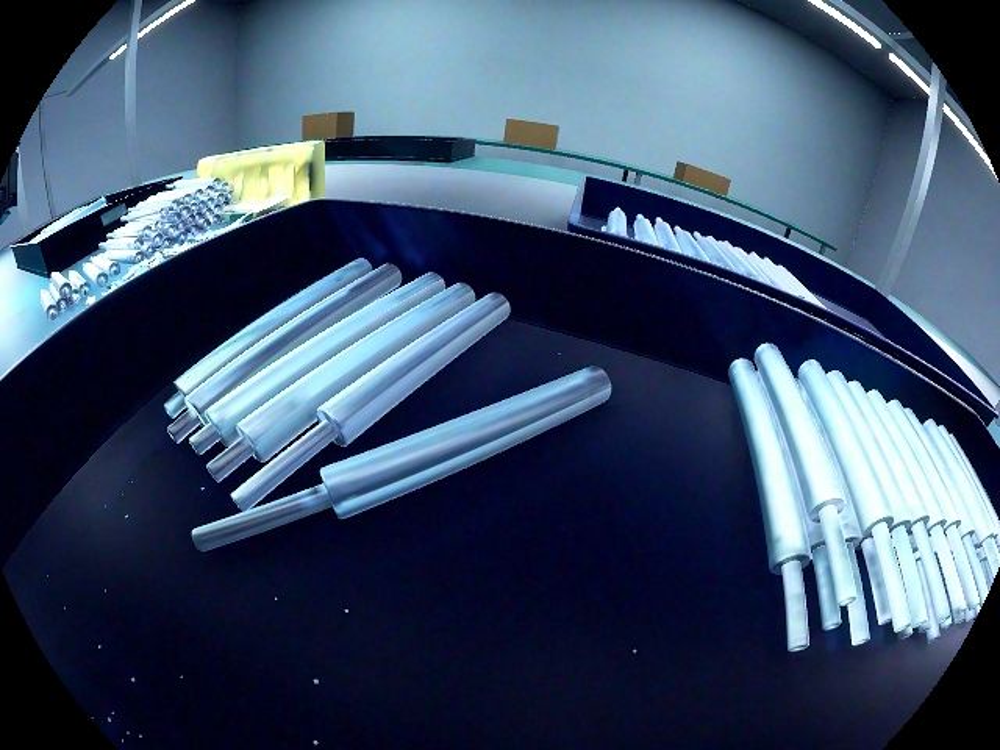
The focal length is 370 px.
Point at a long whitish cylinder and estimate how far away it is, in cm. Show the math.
Position in the image: (421, 364)
Opposite edges: (354, 381), (382, 416)
Span in pixels = sqrt((382 - 354)^2 + (416 - 381)^2) = 45 px
Physical span ≈ 1.5 cm
Depth = focal length * physical span / span in pixels = 370 * 1.5 / 45 = 12.3 cm
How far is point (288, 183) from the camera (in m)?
0.354
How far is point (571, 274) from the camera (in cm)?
17.6
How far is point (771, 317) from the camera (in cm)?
15.2
